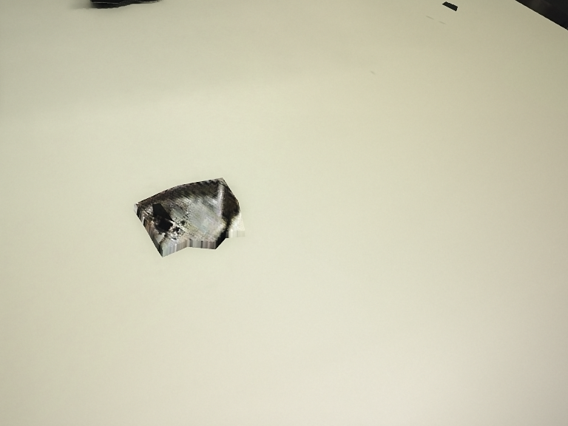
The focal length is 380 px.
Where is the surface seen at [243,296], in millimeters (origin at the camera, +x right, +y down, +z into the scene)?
(-20, 41, 187)

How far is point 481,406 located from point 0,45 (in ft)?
1.24

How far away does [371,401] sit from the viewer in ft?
0.54

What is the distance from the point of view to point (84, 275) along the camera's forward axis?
178mm

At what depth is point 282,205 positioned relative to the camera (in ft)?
0.75

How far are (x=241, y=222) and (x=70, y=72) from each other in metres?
0.18

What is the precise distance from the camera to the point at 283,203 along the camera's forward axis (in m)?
0.23

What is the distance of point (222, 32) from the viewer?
35.2 centimetres

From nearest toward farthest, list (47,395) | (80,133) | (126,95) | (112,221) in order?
(47,395)
(112,221)
(80,133)
(126,95)

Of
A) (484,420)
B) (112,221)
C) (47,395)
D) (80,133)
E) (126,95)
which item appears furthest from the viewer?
(126,95)

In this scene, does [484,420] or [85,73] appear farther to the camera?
[85,73]

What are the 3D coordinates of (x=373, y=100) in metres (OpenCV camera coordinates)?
(0.076, -0.095, 0.324)

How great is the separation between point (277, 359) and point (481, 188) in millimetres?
196

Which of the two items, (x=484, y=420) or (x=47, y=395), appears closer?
(x=47, y=395)

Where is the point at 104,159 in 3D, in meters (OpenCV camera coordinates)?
(-0.107, -0.032, 0.227)

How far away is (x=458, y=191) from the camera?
0.878ft

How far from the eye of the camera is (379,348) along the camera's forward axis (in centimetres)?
18.2

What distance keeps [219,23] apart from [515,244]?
31.3cm

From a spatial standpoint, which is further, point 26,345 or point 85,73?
point 85,73

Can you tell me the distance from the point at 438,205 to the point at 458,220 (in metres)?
0.01

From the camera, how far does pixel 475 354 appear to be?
18.9cm

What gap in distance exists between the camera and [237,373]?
0.16 meters

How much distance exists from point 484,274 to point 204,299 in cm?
16.1
